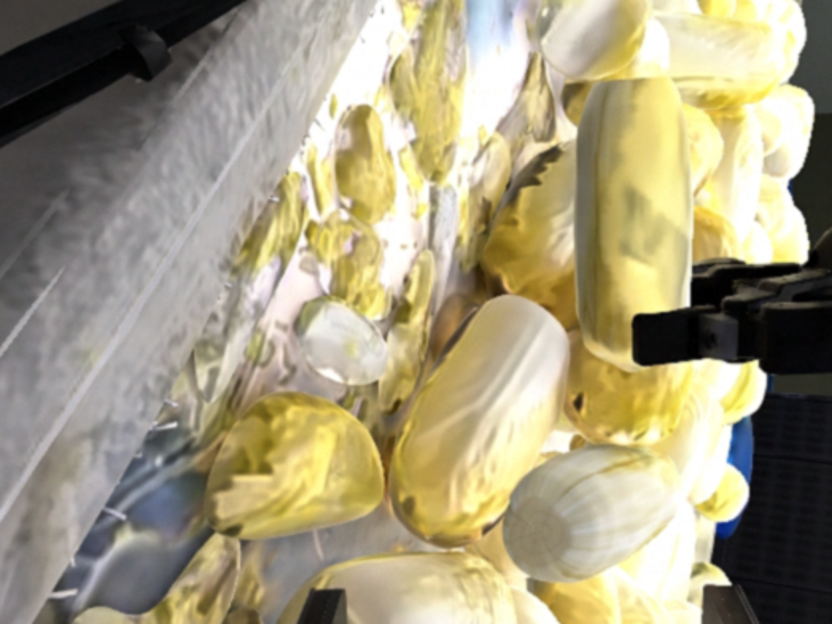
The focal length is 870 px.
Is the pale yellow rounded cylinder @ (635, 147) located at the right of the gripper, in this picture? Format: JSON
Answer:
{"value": true}
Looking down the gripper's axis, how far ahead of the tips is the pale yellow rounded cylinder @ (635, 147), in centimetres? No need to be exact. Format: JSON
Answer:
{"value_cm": 18}
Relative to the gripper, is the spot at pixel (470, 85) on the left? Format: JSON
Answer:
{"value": true}
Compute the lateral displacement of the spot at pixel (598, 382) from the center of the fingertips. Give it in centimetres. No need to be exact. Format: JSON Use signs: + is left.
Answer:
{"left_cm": -5}
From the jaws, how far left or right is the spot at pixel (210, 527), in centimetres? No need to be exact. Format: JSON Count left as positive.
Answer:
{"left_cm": 11}
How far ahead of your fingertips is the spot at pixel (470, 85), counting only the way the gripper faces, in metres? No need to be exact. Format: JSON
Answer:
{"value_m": 0.34}
